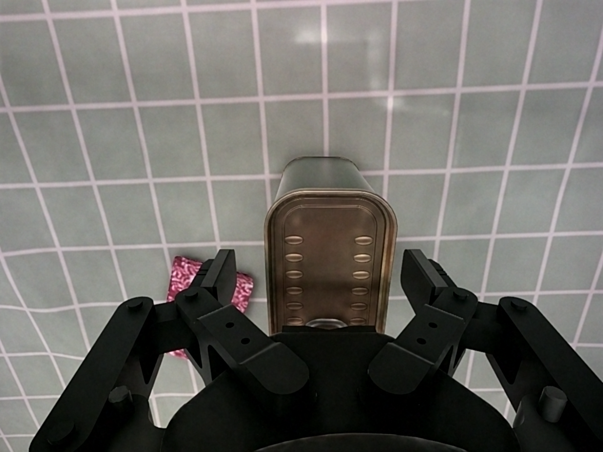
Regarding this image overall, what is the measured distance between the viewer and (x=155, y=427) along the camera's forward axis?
0.269 feet

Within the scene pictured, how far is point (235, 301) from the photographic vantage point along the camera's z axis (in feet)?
0.786

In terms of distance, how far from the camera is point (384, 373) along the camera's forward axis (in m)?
0.079

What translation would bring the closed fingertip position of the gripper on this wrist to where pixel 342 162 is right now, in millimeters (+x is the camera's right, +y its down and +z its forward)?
(15, -55, 17)

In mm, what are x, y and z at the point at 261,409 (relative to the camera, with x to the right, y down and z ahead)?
(-10, 44, 78)

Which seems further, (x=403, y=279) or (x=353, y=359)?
(x=403, y=279)

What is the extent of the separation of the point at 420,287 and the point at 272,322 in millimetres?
68

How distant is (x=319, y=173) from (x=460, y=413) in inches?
4.39

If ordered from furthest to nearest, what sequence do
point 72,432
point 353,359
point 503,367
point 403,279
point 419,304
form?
point 403,279, point 419,304, point 503,367, point 353,359, point 72,432

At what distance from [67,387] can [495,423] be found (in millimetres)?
106

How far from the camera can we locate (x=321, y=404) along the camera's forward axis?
8.1 centimetres

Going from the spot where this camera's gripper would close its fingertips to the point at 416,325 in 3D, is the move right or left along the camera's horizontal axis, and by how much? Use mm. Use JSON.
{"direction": "right", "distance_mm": 26}

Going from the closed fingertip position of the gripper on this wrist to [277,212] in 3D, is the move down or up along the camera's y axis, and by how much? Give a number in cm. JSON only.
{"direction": "up", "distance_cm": 2.4}

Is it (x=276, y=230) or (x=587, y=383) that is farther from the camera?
(x=276, y=230)

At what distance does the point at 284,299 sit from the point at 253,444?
0.251ft

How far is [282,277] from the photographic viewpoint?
0.468 ft

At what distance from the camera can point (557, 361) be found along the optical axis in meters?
0.092

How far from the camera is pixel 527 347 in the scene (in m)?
0.099

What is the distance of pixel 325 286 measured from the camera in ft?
0.473

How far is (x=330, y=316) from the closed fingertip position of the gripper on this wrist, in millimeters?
34

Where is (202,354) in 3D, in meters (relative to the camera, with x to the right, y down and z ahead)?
(-0.033, 0.043, 0.108)

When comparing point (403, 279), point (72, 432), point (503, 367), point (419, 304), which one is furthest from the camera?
point (403, 279)

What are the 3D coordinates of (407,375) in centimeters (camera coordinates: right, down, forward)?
(2.5, 3.6, 7.8)

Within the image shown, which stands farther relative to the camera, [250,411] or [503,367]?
[503,367]

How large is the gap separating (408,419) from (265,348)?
39 mm

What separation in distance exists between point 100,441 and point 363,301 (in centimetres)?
10.4

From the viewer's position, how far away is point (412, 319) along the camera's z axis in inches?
3.98
